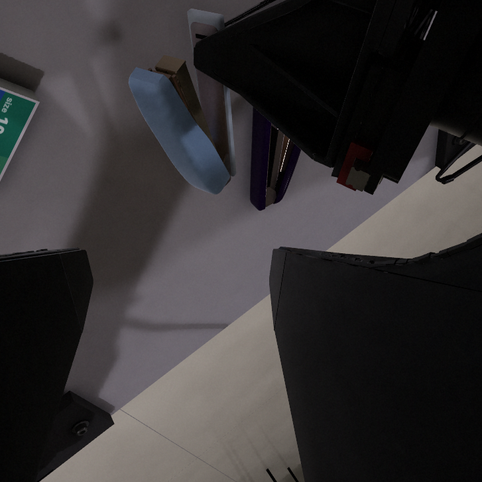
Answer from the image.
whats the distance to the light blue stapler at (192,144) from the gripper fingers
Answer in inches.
About 4.0 inches
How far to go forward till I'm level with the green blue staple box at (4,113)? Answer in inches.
About 4.4 inches
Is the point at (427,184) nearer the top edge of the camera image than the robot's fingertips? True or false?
True
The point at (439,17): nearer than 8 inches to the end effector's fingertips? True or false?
True
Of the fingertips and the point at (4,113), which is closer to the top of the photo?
The point at (4,113)
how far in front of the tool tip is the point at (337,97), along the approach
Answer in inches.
About 2.9 inches
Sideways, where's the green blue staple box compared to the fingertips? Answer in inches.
Left: 3.4 inches
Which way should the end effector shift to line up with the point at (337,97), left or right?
Right
